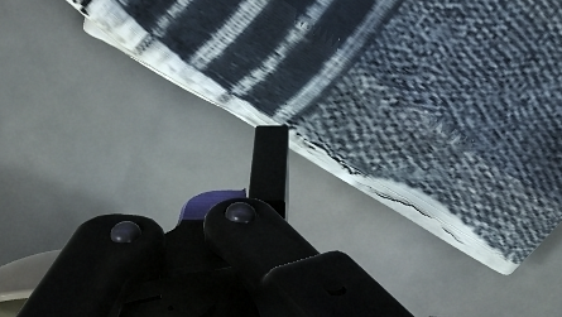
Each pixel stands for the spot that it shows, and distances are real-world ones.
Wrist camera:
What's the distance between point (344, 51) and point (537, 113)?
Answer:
roughly 3.1 inches
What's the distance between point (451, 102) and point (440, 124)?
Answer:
roughly 0.4 inches
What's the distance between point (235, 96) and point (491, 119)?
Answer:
roughly 3.9 inches
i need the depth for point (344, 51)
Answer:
roughly 10.8 inches
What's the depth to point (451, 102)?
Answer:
roughly 11.0 inches
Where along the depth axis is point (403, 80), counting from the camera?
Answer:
roughly 10.9 inches
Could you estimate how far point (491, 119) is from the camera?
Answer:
roughly 11.1 inches
